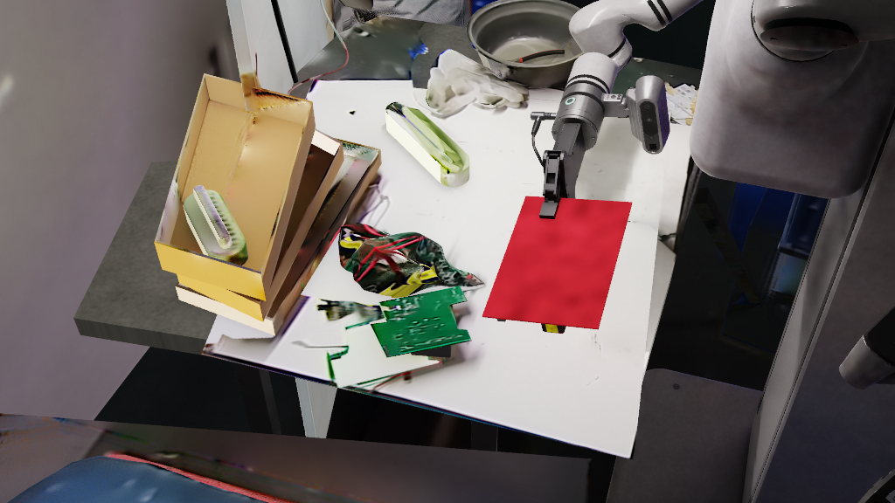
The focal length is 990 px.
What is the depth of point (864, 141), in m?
0.96
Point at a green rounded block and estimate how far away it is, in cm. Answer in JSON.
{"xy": [408, 119], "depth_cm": 136.0}
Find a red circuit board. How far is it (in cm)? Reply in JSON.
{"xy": [551, 292], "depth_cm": 103.5}
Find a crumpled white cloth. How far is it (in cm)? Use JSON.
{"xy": [475, 84], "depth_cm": 145.5}
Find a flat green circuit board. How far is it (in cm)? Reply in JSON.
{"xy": [423, 326], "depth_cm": 109.3}
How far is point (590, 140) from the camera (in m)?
1.20
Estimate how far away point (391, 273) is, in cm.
114.3
